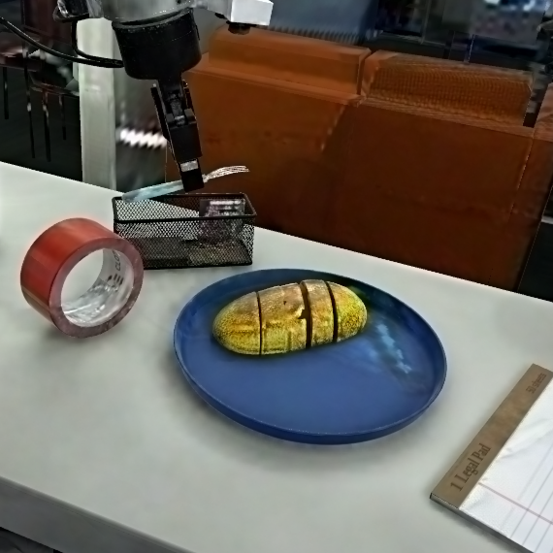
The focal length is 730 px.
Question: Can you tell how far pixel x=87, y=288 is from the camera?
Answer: 73.8 cm.

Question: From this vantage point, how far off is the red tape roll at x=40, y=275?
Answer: 61.8 cm.

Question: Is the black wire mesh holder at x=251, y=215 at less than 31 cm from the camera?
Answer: No.

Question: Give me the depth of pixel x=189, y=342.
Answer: 66.8 cm.

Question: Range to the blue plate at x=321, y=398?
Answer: 62.0 cm.

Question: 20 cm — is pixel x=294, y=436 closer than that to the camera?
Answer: No.

